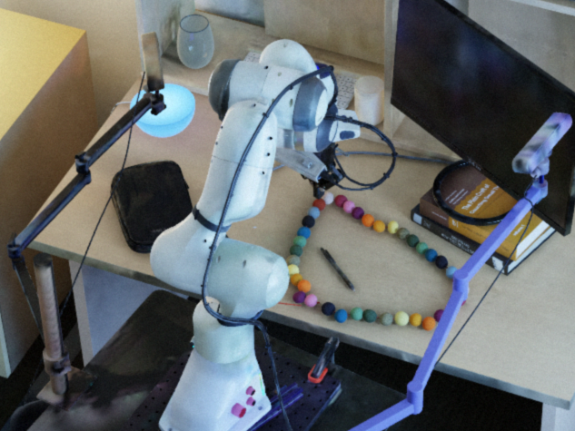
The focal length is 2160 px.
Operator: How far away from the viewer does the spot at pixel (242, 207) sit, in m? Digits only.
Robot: 3.79
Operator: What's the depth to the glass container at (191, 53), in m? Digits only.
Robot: 4.83
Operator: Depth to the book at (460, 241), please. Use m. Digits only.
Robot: 4.45
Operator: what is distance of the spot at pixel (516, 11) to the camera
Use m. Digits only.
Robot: 4.61
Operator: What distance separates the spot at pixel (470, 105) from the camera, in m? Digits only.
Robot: 4.34
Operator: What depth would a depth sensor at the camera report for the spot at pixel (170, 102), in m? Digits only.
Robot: 4.71
